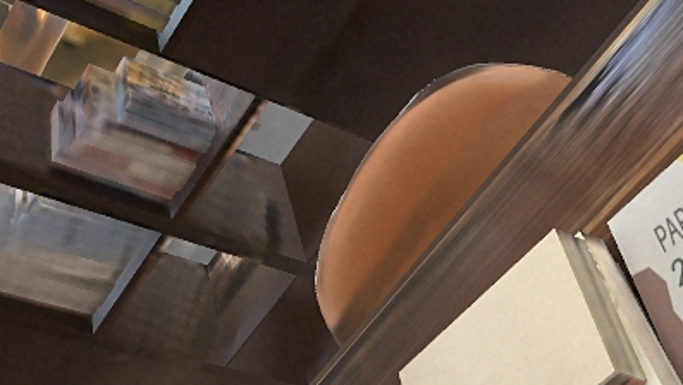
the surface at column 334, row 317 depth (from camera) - 1.4m
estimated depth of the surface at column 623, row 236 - 1.0m
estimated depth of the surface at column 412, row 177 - 1.3m
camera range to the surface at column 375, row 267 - 1.4m
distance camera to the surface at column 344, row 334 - 1.4m
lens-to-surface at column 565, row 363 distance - 0.9m
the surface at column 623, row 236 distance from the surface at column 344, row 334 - 0.5m
